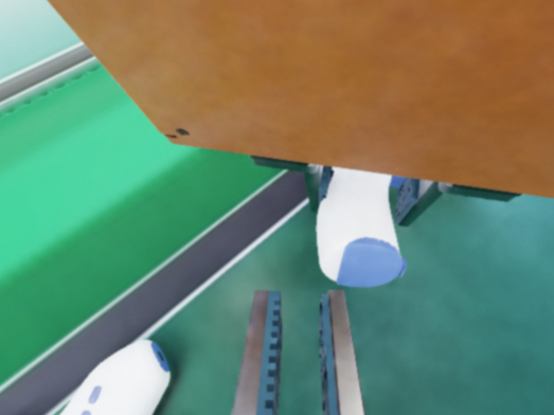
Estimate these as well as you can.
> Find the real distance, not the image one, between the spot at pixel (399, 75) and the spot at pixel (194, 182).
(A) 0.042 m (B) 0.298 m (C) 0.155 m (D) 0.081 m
(B) 0.298 m
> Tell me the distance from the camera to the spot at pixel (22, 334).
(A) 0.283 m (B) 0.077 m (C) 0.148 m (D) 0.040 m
(A) 0.283 m
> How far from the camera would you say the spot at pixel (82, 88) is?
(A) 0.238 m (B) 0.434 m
(B) 0.434 m
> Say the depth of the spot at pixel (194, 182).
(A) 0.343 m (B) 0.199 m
(A) 0.343 m
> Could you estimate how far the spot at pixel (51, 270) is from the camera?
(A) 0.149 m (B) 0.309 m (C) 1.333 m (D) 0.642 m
(B) 0.309 m
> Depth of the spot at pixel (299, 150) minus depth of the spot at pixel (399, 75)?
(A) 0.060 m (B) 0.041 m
(B) 0.041 m
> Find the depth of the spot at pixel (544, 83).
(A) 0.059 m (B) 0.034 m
(A) 0.059 m
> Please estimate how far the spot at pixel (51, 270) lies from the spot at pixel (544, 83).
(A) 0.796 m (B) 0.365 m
(B) 0.365 m
